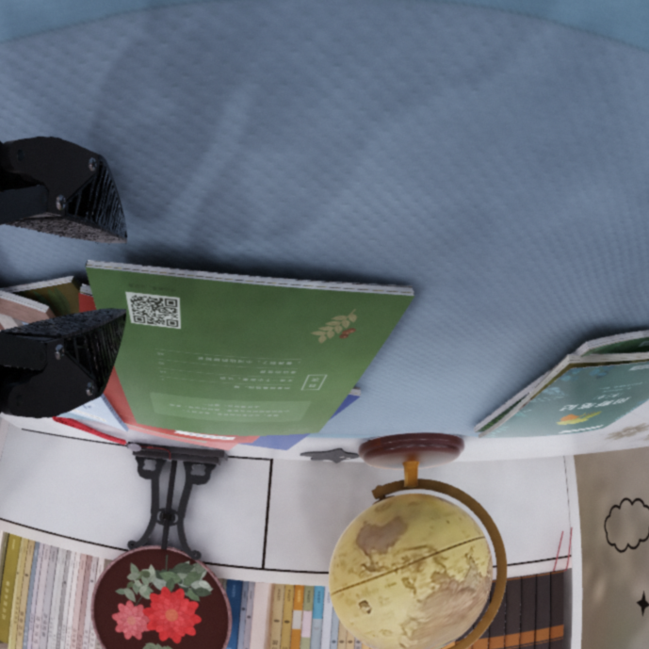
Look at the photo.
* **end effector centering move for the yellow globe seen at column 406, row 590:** 18.7 cm right / 31.3 cm down
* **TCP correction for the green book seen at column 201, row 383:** 1.3 cm right / 7.2 cm down
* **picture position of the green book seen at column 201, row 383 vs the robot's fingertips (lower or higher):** lower
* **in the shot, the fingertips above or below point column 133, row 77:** below
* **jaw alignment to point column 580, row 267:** 23.3 cm right / 0.6 cm up
